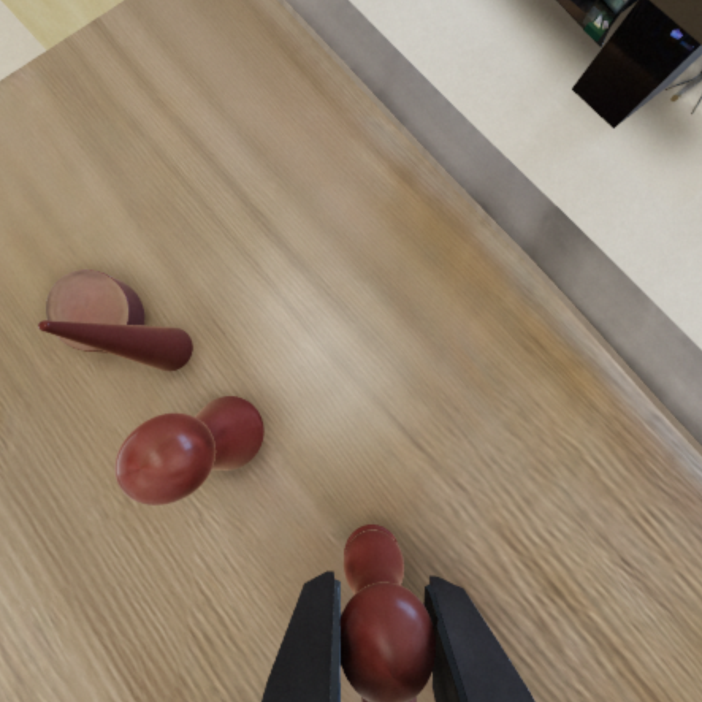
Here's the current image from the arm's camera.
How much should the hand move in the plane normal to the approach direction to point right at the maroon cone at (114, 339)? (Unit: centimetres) left: 10.6 and up: 8.1
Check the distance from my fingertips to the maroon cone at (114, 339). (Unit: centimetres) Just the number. 13.8
